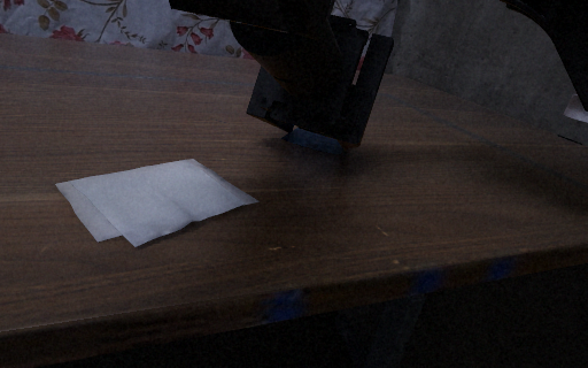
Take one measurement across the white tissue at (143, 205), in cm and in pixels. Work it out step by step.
True size ≈ 10.9 cm
Endpoints: (78, 218), (239, 188)
Size in pixels = √((239 - 78)² + (218 - 188)²) = 164 px
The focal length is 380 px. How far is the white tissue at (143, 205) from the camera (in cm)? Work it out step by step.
Distance from the camera = focal length · true size / size in pixels = 380 · 10.9 / 164 = 25.3 cm
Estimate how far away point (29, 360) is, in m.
0.164
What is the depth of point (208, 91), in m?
0.552
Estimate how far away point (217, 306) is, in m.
0.191
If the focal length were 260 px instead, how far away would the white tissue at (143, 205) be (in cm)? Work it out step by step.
Distance from the camera = focal length · true size / size in pixels = 260 · 10.9 / 164 = 17.3 cm
